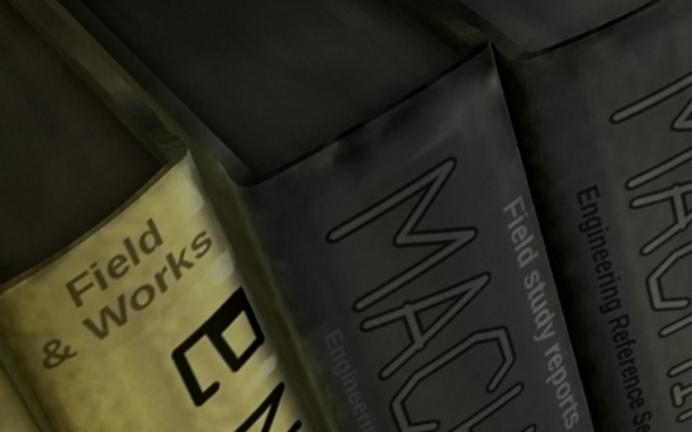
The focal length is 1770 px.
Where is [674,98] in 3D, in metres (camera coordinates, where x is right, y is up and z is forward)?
(0.042, 0.015, 0.222)

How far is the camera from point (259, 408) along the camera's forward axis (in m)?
0.216

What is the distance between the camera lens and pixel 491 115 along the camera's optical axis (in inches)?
8.33

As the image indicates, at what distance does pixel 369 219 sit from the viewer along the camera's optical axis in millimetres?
207

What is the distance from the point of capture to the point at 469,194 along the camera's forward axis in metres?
0.214

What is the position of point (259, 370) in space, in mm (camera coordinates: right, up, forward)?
(-10, -19, 214)

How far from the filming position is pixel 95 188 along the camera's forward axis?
200 mm

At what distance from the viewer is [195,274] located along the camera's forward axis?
0.662 ft

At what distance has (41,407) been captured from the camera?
199mm

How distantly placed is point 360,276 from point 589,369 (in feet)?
0.163

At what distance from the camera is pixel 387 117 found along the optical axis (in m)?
0.202

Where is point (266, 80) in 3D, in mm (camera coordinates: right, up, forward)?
(-9, 16, 216)

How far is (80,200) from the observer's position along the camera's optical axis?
0.199 metres

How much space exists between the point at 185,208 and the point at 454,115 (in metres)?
0.034
